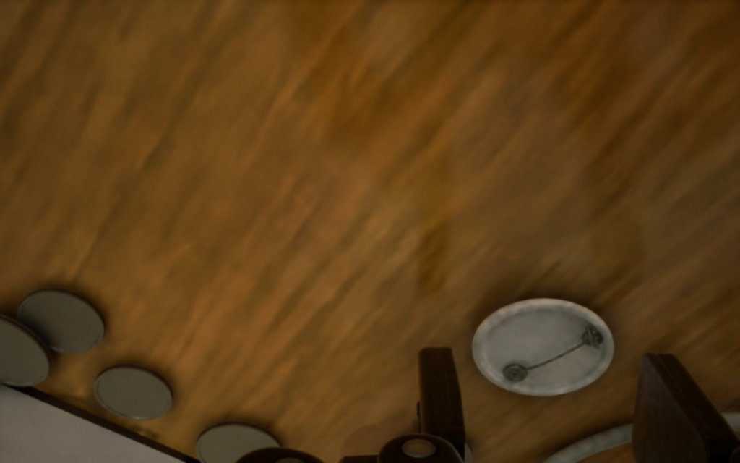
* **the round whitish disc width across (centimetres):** 2.9
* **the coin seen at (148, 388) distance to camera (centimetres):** 19.1
